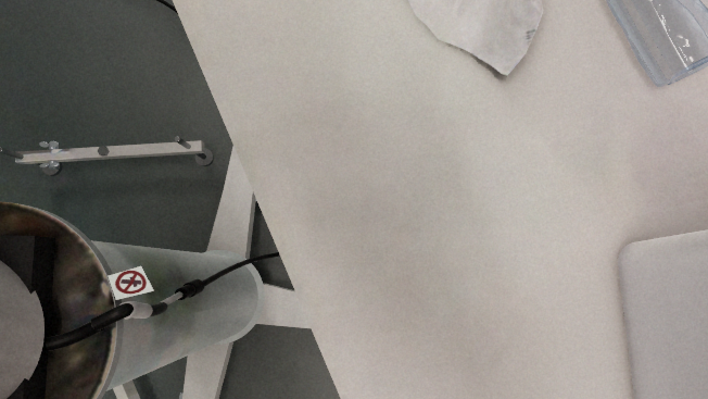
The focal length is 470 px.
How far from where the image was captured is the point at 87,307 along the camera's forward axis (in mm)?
437

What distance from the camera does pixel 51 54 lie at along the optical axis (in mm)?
1279

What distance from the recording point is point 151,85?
1255 mm

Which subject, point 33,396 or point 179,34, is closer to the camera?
point 33,396

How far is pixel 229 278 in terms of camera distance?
88.3 centimetres

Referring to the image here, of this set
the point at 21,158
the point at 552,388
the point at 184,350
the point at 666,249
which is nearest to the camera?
the point at 666,249

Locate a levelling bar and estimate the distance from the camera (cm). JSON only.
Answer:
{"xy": [50, 159], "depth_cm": 112.1}

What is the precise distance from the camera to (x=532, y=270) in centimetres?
41.0

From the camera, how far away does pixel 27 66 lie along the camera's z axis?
1.276m

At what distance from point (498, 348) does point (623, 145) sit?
0.712ft

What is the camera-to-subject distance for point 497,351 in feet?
1.315

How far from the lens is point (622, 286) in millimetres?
397

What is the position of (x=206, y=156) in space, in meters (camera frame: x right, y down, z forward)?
(-0.362, -0.103, 1.209)

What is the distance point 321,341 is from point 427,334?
3.66 inches

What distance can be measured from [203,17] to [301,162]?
16.4 cm

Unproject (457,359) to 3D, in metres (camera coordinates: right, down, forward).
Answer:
(0.092, 0.141, 0.401)

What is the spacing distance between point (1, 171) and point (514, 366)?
133.6 centimetres

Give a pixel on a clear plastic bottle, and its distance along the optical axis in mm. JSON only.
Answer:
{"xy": [656, 19], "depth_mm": 394}

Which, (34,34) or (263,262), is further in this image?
(34,34)
